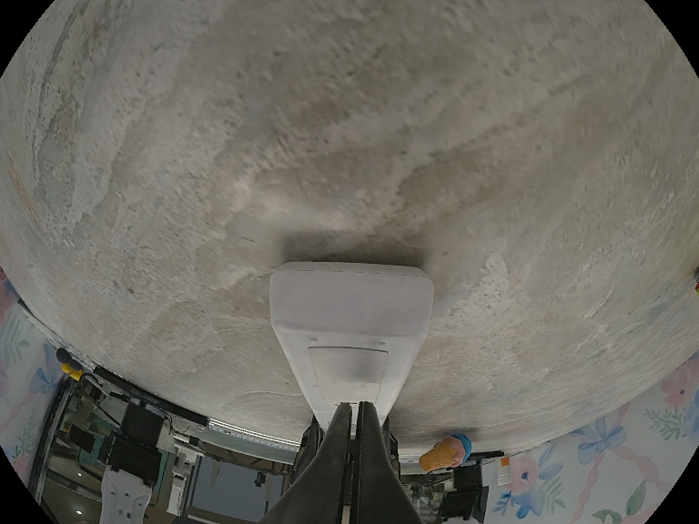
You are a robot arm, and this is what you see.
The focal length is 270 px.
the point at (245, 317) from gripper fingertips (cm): 6.2
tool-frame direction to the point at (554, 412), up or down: down
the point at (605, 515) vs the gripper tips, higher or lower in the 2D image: lower
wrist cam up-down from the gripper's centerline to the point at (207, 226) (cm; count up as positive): +6.6
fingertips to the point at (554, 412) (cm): 32.2
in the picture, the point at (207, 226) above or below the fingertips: above
